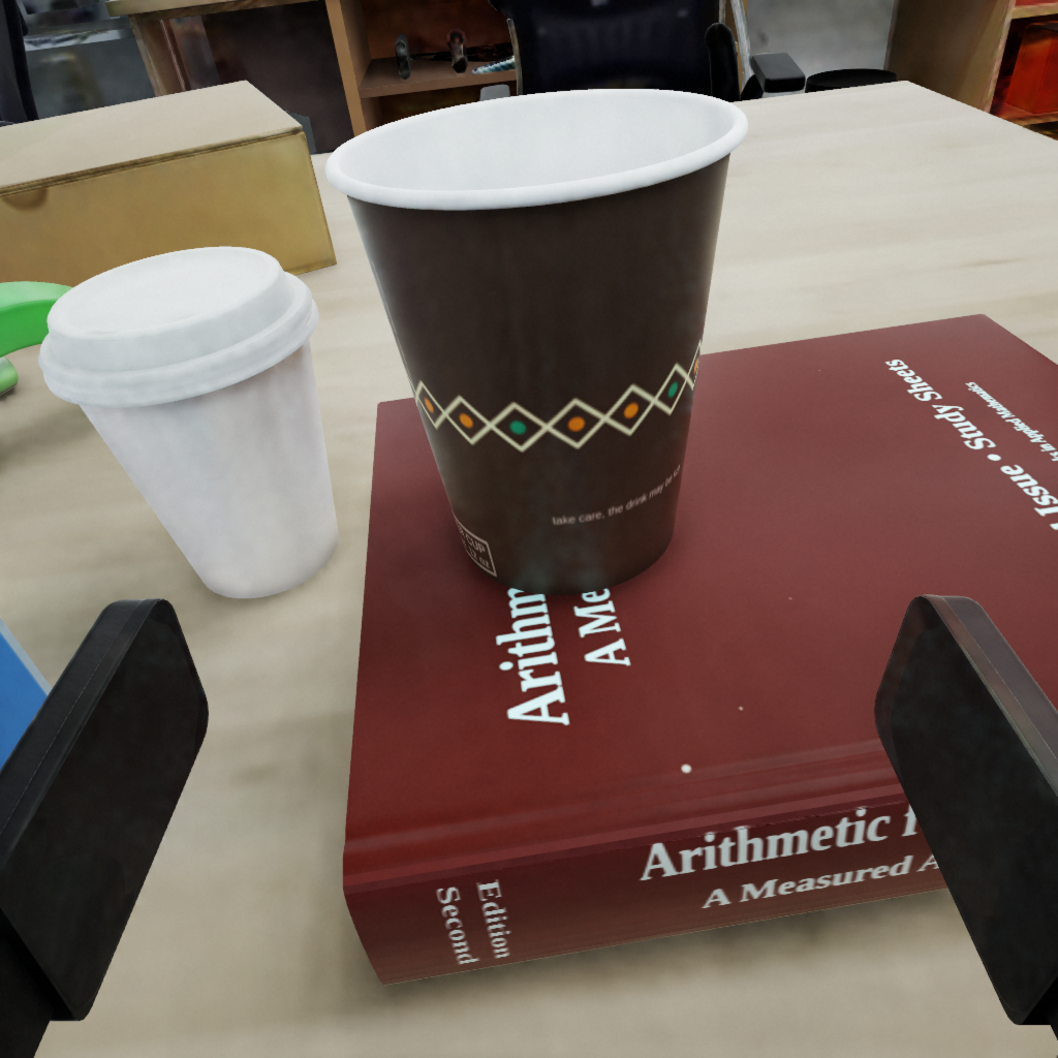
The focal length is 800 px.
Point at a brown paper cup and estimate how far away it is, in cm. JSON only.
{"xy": [559, 197], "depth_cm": 13.6}
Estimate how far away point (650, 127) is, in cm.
19.7
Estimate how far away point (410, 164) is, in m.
0.199
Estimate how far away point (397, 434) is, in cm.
28.6
